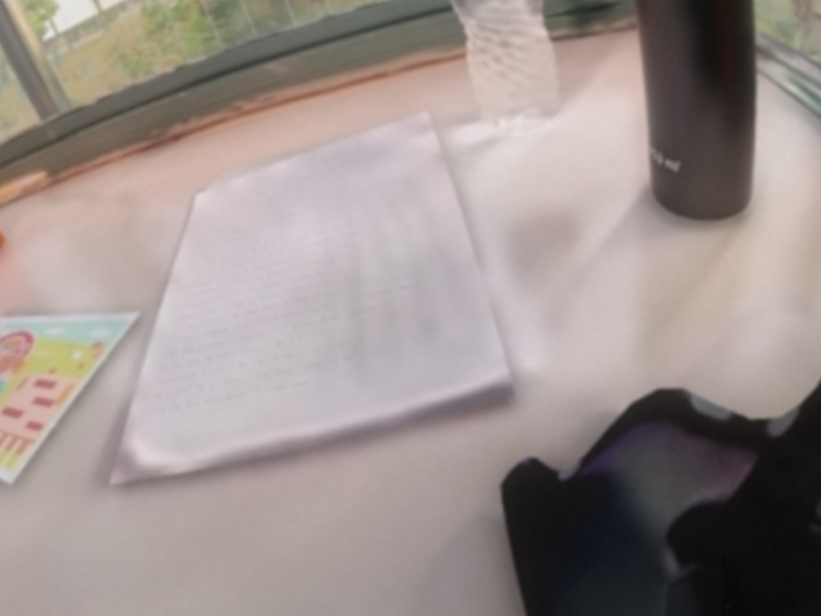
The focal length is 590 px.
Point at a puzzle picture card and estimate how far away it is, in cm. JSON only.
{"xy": [11, 427], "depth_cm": 33.0}
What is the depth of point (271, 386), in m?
0.285
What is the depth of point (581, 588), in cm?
14.4
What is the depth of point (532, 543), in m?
0.173
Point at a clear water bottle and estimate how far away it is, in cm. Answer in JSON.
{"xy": [508, 3], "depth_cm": 34.5}
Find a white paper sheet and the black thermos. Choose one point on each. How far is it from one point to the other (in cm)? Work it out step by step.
White paper sheet: pixel (390, 306), depth: about 30.4 cm
Black thermos: pixel (685, 62), depth: about 23.1 cm
Difference across the image: about 17.8 cm
Depth difference = 30.4 - 23.1 = 7.3 cm
Total distance = sqrt(difference across the image^2 + depth difference^2) = sqrt(17.8^2 + 7.3^2) = 19.2 cm
